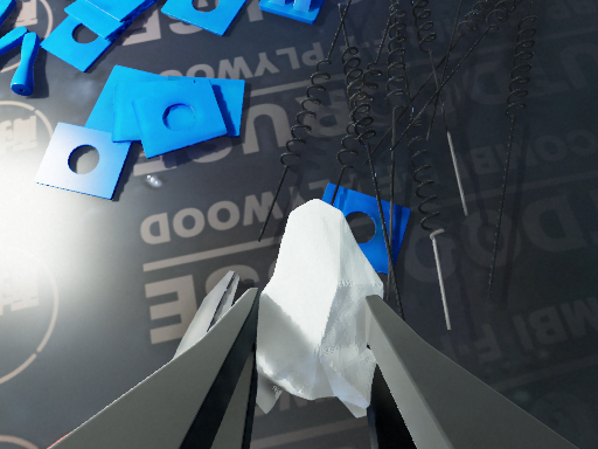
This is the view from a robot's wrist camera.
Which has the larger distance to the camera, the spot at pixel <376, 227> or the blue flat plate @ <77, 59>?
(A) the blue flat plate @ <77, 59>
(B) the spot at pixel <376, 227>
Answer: (A)
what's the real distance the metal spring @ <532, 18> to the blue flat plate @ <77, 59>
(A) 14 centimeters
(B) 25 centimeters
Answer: (B)
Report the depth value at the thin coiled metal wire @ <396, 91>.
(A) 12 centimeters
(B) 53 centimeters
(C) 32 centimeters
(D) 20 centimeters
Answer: (D)
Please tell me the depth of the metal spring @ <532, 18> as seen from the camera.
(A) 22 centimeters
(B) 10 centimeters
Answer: (A)
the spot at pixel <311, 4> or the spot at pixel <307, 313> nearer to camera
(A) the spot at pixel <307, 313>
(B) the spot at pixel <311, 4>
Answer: (A)
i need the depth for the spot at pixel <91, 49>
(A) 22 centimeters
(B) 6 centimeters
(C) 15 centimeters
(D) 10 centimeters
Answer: (A)
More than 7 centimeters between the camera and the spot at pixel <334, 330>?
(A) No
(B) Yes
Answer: (B)
